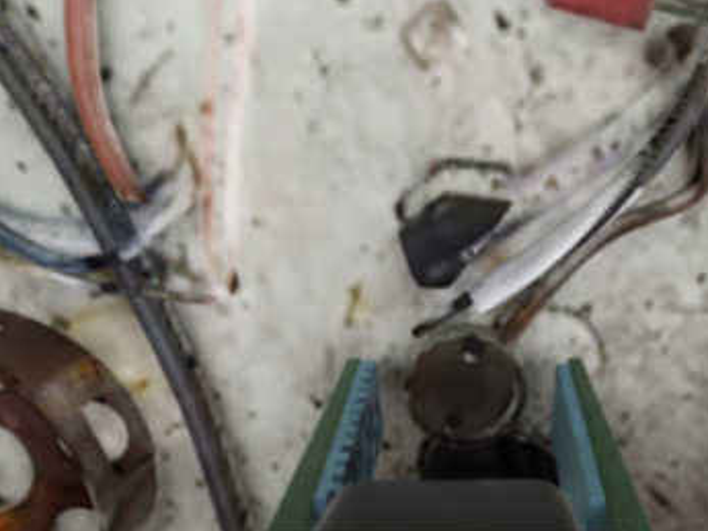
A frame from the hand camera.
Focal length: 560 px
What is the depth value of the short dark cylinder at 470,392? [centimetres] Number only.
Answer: 14.4
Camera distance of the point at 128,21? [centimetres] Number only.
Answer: 15.7
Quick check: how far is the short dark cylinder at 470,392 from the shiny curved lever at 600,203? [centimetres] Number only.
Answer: 5.9
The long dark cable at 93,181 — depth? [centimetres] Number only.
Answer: 15.8
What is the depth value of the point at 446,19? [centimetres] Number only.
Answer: 14.0
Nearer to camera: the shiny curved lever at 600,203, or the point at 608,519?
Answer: point at 608,519
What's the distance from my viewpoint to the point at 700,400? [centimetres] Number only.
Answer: 14.1
